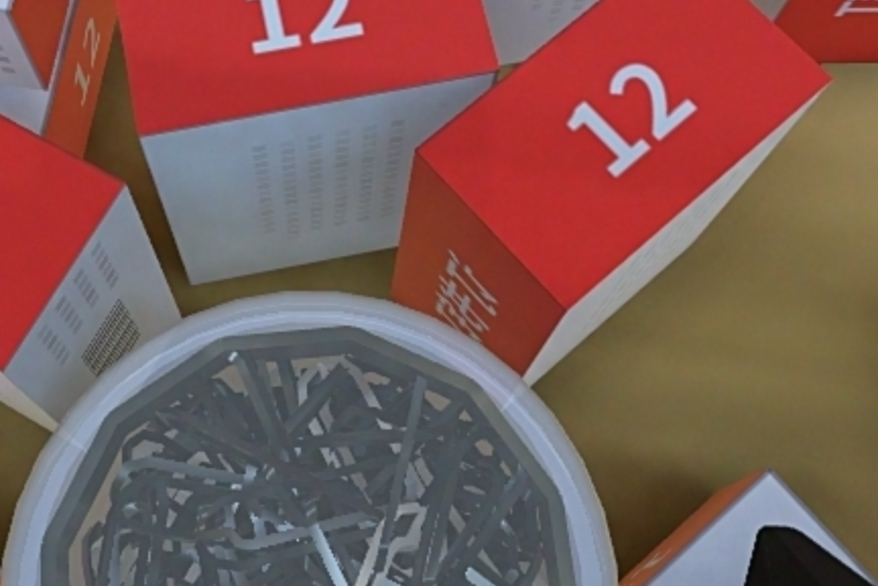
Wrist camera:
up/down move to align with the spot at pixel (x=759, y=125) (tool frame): 2.7 cm up
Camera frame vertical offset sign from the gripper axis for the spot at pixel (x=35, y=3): up
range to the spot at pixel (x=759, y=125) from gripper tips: 5.5 cm
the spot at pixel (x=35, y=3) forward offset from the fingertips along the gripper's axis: 5.6 cm
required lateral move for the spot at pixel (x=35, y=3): left
